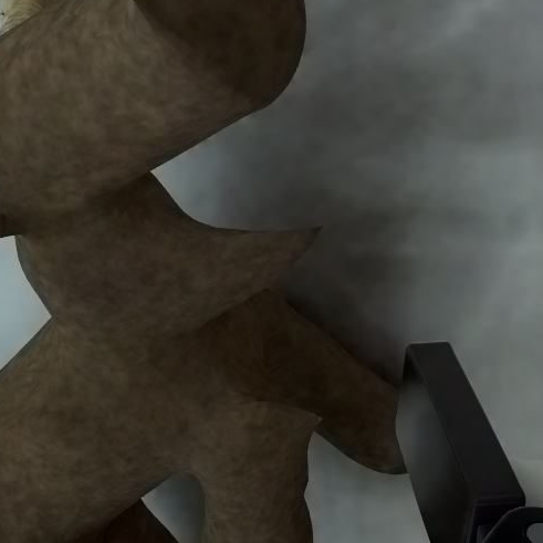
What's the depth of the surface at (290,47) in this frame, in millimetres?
approx. 117 mm
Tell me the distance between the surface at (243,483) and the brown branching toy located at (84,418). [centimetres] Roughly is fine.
approx. 4 cm
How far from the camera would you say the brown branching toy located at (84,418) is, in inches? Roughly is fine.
approx. 7 in
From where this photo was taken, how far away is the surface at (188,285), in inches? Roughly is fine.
approx. 6 in
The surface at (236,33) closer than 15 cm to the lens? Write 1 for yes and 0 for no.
1
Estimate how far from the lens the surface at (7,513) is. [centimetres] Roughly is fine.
approx. 19 cm
